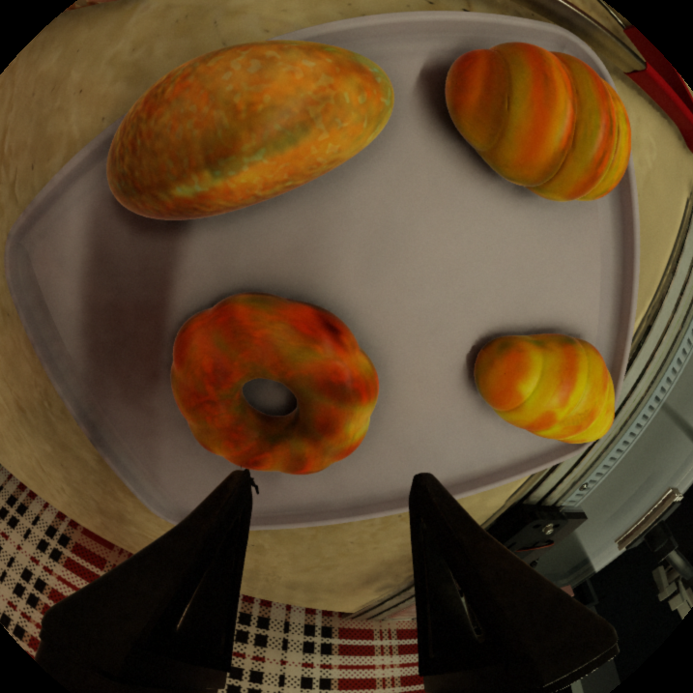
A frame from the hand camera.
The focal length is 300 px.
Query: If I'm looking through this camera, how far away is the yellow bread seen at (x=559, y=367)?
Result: ~0.119 metres
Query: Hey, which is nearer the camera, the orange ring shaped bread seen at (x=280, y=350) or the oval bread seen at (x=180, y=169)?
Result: The oval bread
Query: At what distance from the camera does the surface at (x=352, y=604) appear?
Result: ~0.328 metres
